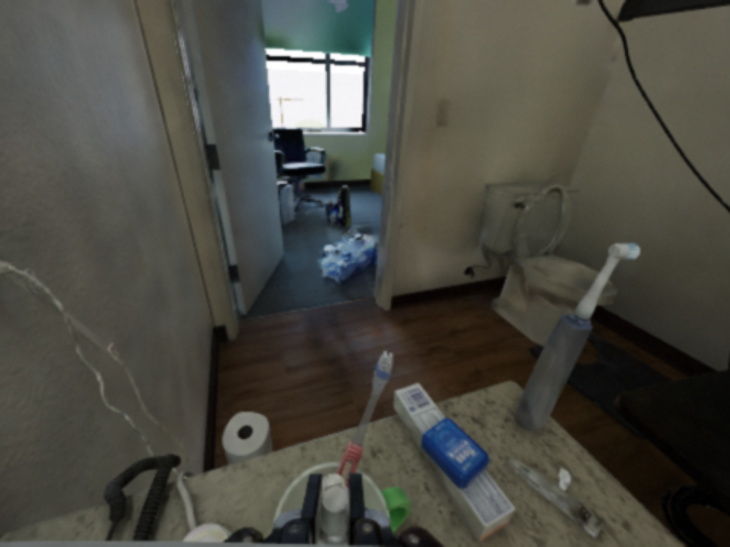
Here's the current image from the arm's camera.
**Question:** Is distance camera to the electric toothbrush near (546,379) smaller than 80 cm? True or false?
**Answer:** True.

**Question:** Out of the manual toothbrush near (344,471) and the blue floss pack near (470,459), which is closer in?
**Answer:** The manual toothbrush.

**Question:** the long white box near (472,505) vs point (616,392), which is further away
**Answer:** Point (616,392).

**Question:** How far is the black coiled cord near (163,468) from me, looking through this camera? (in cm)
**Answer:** 27.3 cm.

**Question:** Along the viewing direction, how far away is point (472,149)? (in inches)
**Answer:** 65.9 in.

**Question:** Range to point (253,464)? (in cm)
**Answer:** 30.3 cm.

